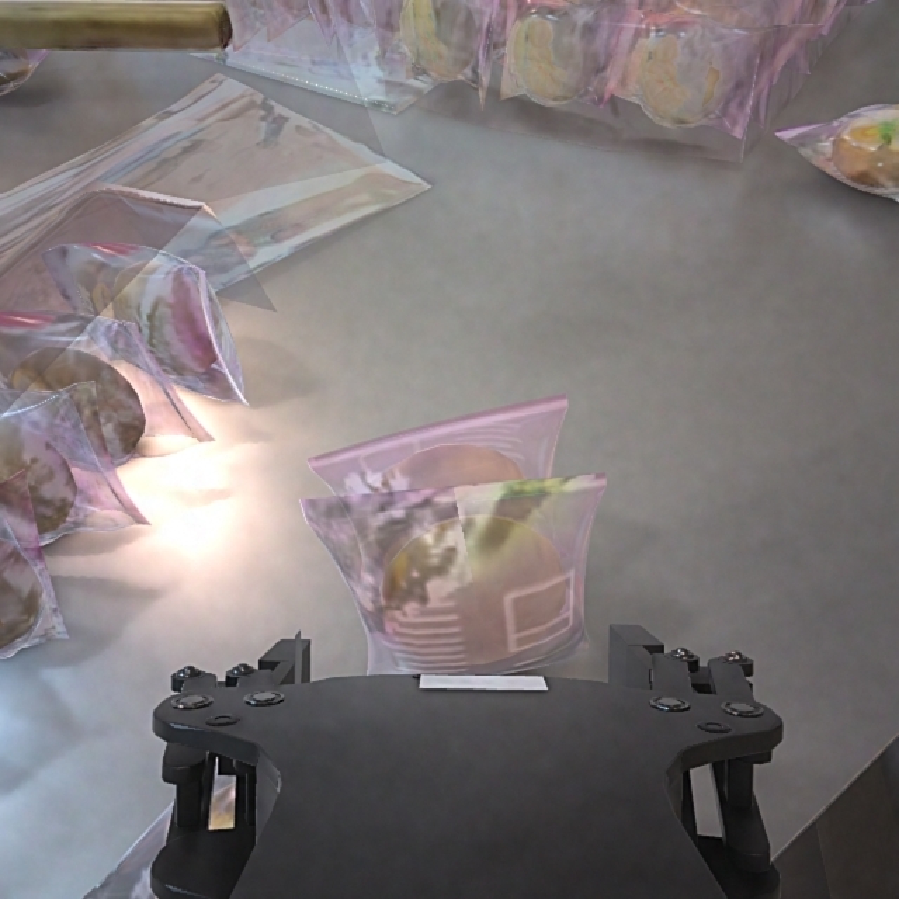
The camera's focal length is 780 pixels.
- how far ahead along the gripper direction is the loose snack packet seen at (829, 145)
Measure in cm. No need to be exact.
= 22
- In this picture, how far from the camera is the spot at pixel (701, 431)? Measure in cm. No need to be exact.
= 31
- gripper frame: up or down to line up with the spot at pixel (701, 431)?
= up
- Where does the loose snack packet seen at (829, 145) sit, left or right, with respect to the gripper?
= right
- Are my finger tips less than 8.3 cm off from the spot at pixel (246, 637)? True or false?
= False.
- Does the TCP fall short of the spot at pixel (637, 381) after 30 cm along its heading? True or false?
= False.
